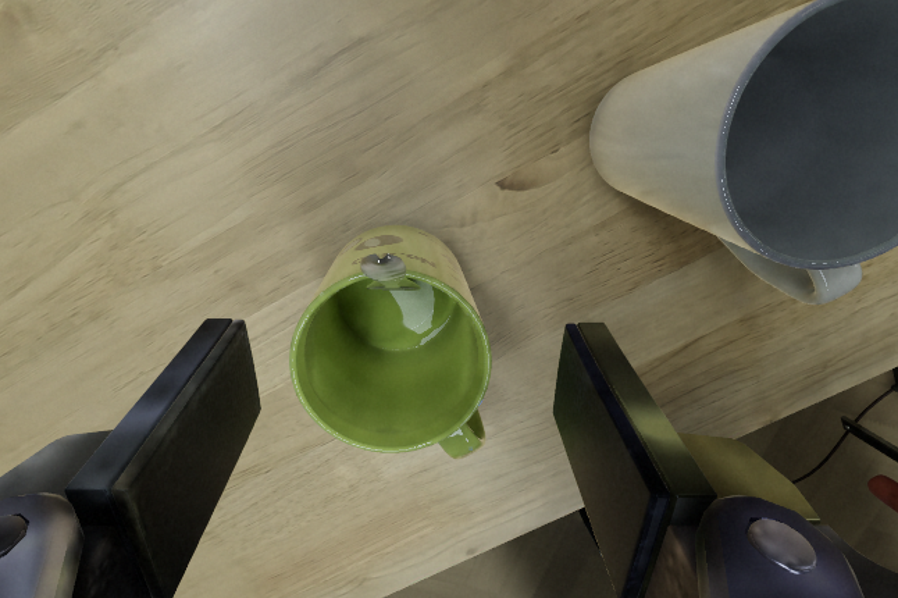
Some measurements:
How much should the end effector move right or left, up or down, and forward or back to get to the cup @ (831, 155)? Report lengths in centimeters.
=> right 16.8, then up 1.5, then forward 11.4
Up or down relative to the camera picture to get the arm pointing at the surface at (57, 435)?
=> down
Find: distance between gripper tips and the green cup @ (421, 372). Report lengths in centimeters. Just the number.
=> 17.8
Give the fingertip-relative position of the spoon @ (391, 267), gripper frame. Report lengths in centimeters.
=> left 0.5, then up 0.2, then forward 3.4
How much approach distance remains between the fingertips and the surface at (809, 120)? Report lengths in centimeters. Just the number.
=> 13.0
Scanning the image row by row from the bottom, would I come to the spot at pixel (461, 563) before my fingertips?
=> yes
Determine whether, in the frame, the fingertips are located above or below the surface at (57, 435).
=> above
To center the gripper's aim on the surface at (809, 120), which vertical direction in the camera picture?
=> up
